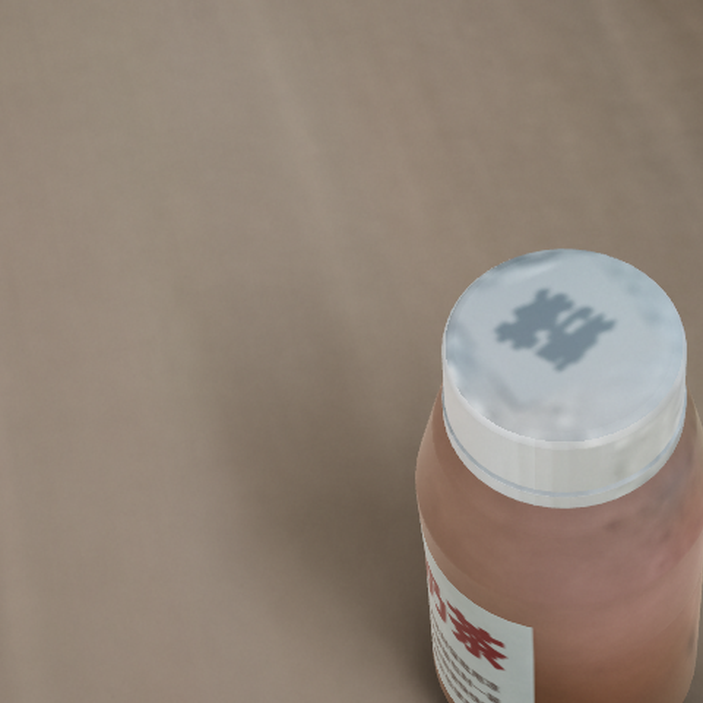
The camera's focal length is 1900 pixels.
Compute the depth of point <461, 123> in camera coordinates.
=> 49 centimeters
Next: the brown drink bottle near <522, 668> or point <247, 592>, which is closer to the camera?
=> the brown drink bottle near <522, 668>
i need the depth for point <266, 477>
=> 44 centimeters
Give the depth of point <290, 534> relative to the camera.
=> 43 centimeters
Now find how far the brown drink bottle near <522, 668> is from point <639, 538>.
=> 5 centimeters
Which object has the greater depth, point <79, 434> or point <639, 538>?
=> point <79, 434>
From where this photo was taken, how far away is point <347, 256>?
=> 47 centimeters
